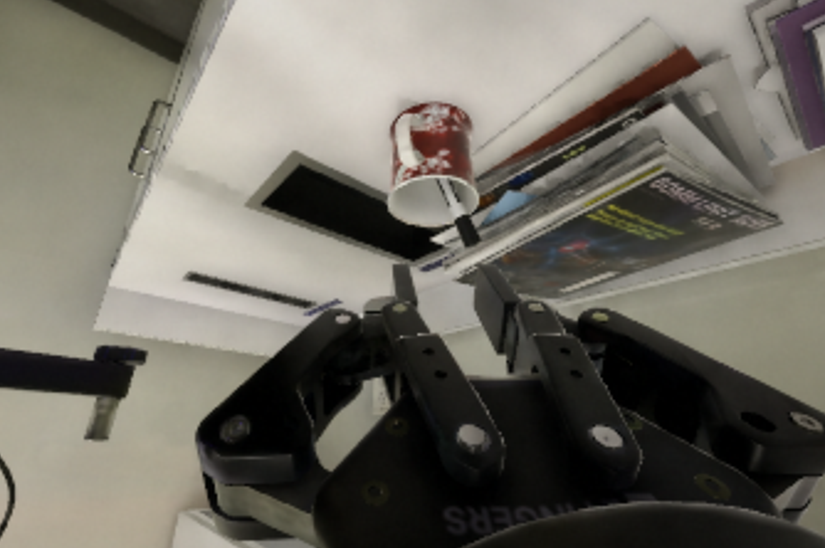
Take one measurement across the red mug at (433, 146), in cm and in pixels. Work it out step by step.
True size ≈ 13.1 cm
Edge pixels: (433, 101), (433, 227)
Apparent size = 227 − 101 = 126 px
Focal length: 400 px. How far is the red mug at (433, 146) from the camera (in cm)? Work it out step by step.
Distance from the camera = focal length × true size ÷ apparent size = 400 × 13.1 ÷ 126 = 41.6 cm
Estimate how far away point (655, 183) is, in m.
0.332
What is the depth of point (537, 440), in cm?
8.2
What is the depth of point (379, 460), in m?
0.078
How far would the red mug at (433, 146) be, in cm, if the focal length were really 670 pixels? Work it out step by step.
Distance from the camera = focal length × true size ÷ apparent size = 670 × 13.1 ÷ 126 = 69.7 cm
